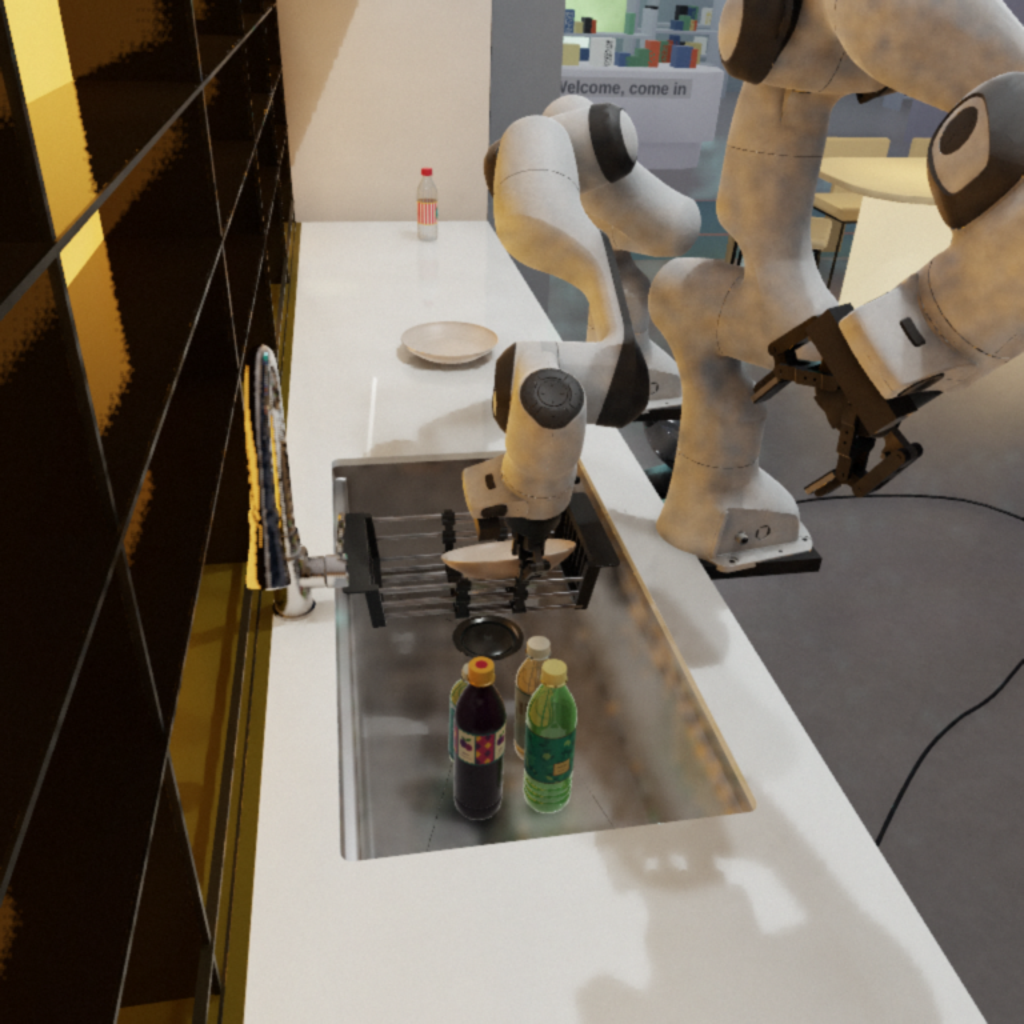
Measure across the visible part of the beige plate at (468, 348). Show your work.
Physical span ≈ 19.7 cm
Edge pixels: (401, 342), (498, 342)
Apparent span = 498 - 401 = 97 px
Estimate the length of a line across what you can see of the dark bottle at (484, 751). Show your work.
Physical span ≈ 5.9 cm
Edge pixels: (454, 751), (503, 751)
Apparent span = 503 - 454 = 49 px
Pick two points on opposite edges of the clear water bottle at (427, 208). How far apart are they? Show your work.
Physical span ≈ 19.5 cm
Edge pixels: (427, 168), (427, 241)
Apparent span = 241 - 168 = 73 px
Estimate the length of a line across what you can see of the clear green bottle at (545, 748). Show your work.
Physical span ≈ 6.1 cm
Edge pixels: (525, 747), (574, 750)
Apparent span = √((574 - 525)² + (750 - 747)²) = 49 px
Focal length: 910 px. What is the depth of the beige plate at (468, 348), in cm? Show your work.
Distance = focal length × physical span / apparent span = 910 × 19.7 / 97 = 184.8 cm
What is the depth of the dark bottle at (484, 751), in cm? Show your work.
Distance = focal length × physical span / apparent span = 910 × 5.9 / 49 = 109.6 cm
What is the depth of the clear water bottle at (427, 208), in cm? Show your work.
Distance = focal length × physical span / apparent span = 910 × 19.5 / 73 = 243.1 cm
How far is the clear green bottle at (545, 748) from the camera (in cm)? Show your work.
Distance = focal length × physical span / apparent span = 910 × 6.1 / 49 = 113.3 cm
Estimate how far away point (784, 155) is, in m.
1.013
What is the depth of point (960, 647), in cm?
244.6
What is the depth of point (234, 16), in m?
1.405
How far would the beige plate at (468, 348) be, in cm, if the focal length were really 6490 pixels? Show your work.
Distance = focal length × physical span / apparent span = 6490 × 19.7 / 97 = 1318.1 cm
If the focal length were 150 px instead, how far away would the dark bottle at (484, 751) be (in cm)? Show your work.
Distance = focal length × physical span / apparent span = 150 × 5.9 / 49 = 18.1 cm
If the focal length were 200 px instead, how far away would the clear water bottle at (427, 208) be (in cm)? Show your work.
Distance = focal length × physical span / apparent span = 200 × 19.5 / 73 = 53.4 cm
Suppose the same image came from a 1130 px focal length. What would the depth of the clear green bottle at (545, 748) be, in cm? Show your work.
Distance = focal length × physical span / apparent span = 1130 × 6.1 / 49 = 140.7 cm
